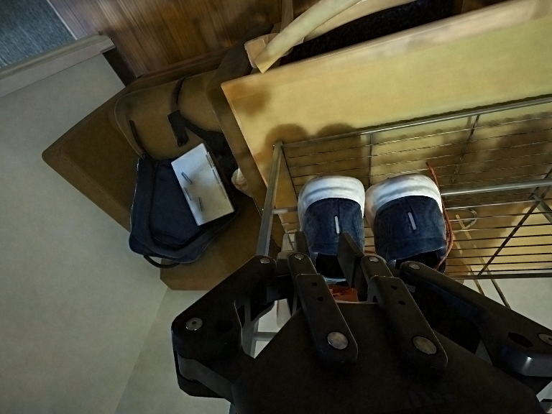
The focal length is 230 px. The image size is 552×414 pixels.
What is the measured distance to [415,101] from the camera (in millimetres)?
448

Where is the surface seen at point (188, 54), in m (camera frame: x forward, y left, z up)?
(1.095, 0.420, 0.732)

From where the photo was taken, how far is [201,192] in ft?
3.123

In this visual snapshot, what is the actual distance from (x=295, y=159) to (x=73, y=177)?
0.797 meters

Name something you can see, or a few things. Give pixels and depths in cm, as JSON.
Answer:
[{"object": "metal shoe rack", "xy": [267, 225], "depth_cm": 37.0}, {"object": "dark backpack", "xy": [162, 204], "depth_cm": 92.1}, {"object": "flat rectangular slab", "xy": [205, 175], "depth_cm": 92.8}]

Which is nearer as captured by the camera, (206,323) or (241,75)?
(206,323)

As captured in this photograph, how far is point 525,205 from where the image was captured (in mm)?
619

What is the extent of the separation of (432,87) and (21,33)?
1772 mm

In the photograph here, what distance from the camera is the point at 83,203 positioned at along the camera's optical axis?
891 millimetres

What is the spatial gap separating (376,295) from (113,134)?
1118 millimetres

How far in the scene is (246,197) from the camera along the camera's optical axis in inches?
41.88

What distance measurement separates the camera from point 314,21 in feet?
0.958

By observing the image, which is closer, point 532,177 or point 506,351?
point 506,351

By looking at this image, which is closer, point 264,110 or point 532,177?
point 264,110

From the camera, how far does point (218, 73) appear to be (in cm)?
59.5

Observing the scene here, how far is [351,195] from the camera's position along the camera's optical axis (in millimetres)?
282

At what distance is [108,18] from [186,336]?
1482 millimetres

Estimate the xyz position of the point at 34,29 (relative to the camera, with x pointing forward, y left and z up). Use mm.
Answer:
(1082, 1147, 843)
